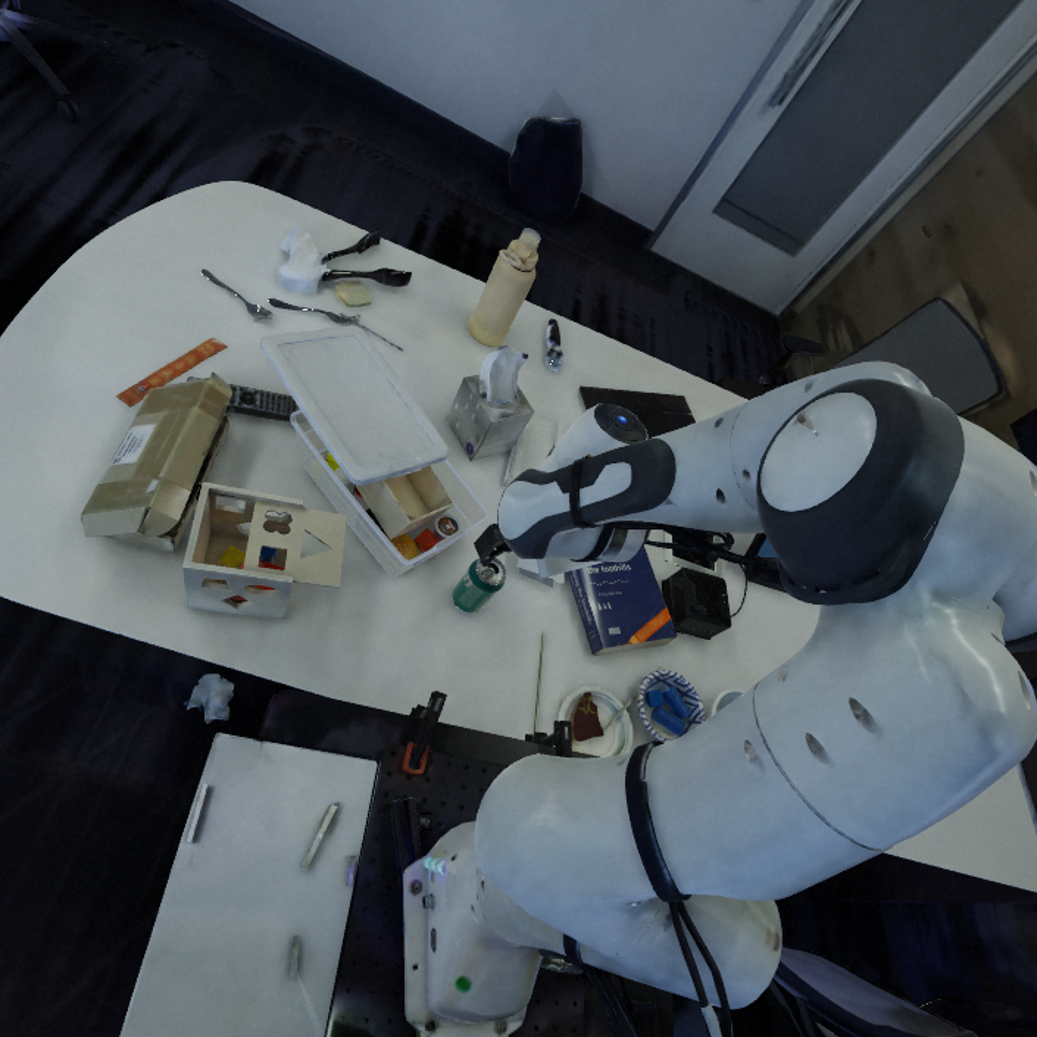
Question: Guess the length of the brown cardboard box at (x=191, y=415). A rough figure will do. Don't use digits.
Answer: twenty-eight centimetres

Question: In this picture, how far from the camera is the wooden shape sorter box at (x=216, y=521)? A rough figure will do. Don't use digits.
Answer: ninety-four centimetres

